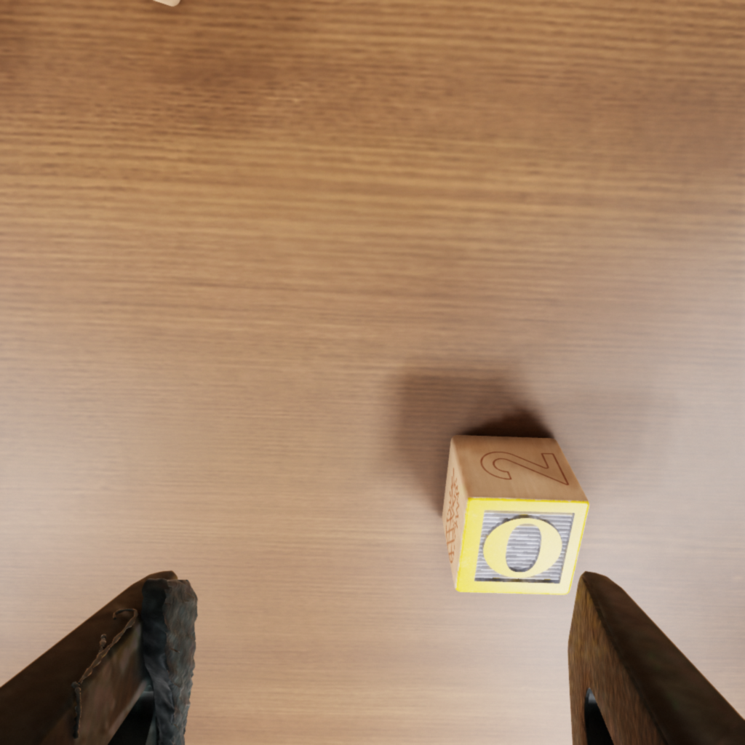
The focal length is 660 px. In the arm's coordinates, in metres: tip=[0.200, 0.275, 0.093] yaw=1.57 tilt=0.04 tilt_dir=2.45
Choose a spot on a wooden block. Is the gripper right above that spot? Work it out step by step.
Wooden block: at (496, 496)
Where the gripper would land: (372, 365)
Gap right in the picture ≈ 0.030 m
Gap up in the picture ≈ -0.021 m
Picture right, in the arm's axes = (cos(yaw), sin(yaw)) = (cos(1.57), sin(1.57)) = (0.001, 1.000)
Picture up, in the arm's axes = (-sin(yaw), cos(yaw)) = (-1.000, 0.001)
Move = gap right · picture right + gap up · picture up = 0.030 · (0.001, 1.000) + (-0.021) · (-1.000, 0.001) = (0.021, 0.030) m
Goal = tip + move = (0.200, 0.275) + (0.021, 0.030) = (0.221, 0.305) m
Length of the move = √(0.021² + 0.030²) = 0.037 m
Lined up (within 0.02 m)? 0.037 ≥ 0.02, so no
